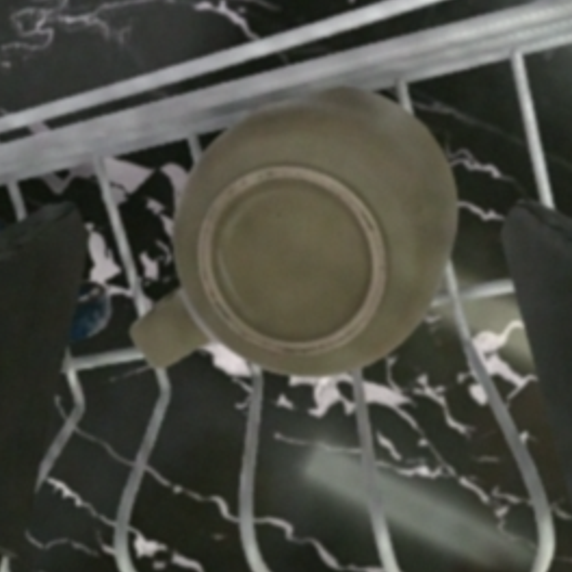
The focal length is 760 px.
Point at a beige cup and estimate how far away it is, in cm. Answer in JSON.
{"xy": [269, 228], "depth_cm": 15.9}
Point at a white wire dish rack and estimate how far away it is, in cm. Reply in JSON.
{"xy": [53, 152], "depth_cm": 19.1}
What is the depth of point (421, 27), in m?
0.217
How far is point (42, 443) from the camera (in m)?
0.134
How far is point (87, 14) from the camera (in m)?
0.236
